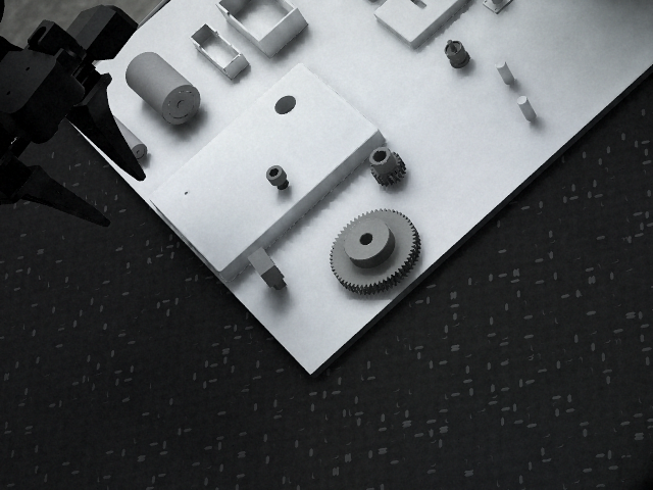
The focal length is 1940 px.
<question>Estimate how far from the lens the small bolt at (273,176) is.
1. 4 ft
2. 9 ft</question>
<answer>1</answer>
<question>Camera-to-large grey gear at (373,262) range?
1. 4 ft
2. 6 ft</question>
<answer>1</answer>
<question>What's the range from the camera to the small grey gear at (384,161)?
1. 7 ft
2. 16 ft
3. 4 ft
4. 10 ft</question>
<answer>3</answer>
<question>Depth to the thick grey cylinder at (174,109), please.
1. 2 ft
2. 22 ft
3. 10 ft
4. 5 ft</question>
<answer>4</answer>
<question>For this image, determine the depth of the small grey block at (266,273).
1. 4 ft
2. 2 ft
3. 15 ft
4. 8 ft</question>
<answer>1</answer>
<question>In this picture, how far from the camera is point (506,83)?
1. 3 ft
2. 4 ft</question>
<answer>2</answer>
